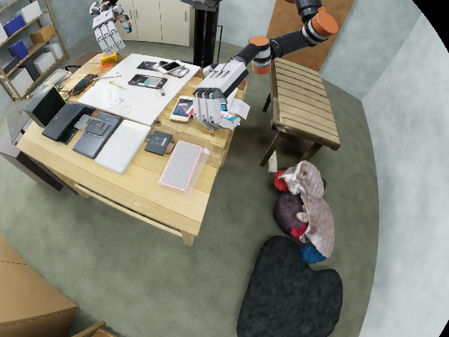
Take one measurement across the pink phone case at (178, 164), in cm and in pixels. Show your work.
Actual size ≈ 10.3 cm
Endpoints: (168, 160), (199, 174)
Size in pixels = √((199 − 168)² + (174 − 160)²) = 34 px
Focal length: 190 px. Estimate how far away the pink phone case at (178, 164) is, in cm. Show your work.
Depth = focal length × actual size ÷ size in pixels = 190 × 10.3 ÷ 34 = 57.6 cm
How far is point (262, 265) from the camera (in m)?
1.032
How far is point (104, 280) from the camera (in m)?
1.076
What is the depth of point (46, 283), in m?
0.950
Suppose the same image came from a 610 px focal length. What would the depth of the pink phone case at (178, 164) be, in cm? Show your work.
Depth = focal length × actual size ÷ size in pixels = 610 × 10.3 ÷ 34 = 184.8 cm
